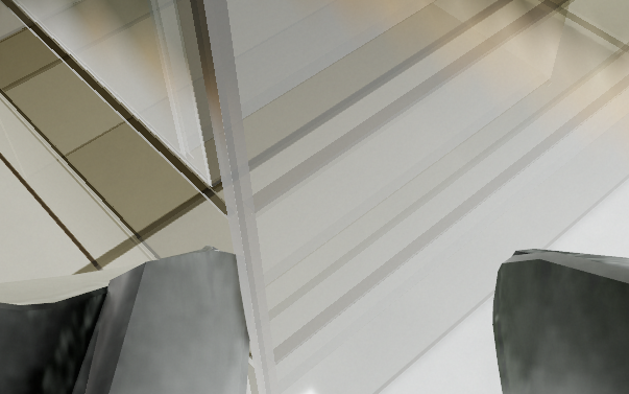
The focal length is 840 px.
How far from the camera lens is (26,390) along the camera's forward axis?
0.135 feet

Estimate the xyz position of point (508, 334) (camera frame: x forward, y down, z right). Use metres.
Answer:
(0.100, 0.016, 0.023)

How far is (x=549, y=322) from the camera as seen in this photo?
0.079m

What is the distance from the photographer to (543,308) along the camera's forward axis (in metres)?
0.081

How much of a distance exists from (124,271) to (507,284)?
0.048 meters

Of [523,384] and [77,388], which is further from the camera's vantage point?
[523,384]

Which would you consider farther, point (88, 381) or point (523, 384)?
point (523, 384)

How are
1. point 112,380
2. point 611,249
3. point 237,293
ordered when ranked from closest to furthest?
1. point 112,380
2. point 237,293
3. point 611,249

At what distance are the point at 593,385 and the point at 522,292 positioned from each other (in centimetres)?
2.4

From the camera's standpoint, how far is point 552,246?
173 millimetres

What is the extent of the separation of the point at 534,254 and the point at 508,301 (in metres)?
0.012

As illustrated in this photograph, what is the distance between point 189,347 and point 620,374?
3.3 cm

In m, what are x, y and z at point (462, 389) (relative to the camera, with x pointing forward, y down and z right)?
(0.153, 0.035, 0.027)

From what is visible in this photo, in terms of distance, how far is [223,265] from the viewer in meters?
0.084

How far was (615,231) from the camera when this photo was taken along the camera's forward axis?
175 mm

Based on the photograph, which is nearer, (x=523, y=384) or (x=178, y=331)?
(x=178, y=331)

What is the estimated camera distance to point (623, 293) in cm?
5.9

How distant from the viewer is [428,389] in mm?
154

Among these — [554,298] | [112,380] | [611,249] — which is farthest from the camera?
[611,249]

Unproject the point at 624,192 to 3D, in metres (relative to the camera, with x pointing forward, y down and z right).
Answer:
(0.181, -0.001, 0.067)

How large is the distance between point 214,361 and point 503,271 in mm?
39

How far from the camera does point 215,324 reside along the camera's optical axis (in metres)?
0.080

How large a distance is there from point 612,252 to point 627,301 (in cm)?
12.0
